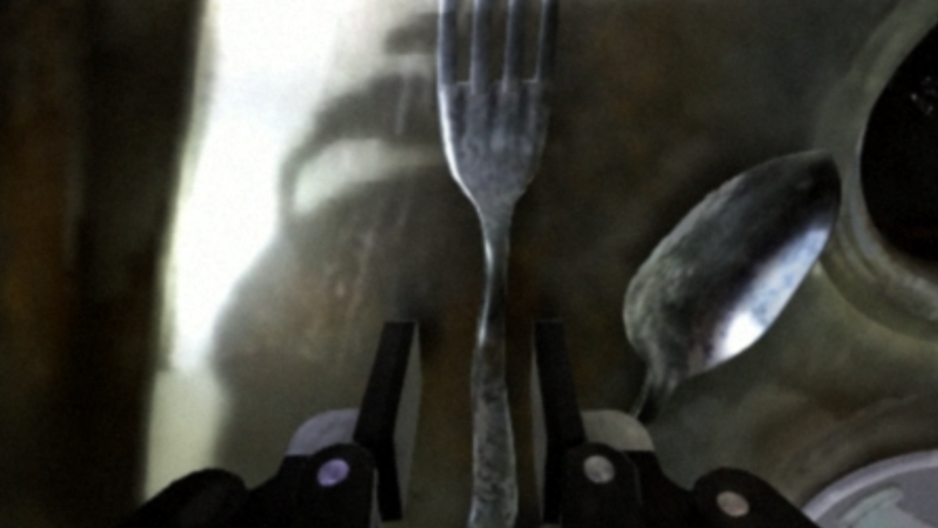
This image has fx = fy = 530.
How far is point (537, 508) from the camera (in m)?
0.15
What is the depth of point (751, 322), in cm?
12.7
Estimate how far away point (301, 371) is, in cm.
13.7
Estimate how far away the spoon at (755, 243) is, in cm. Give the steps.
True size ≈ 5.9 cm
Opposite edges: (641, 358), (835, 164)
Size in pixels = √((835 - 641)² + (358 - 164)²) = 274 px
Distance = focal length × true size / size in pixels = 530 × 5.9 / 274 = 11.4 cm
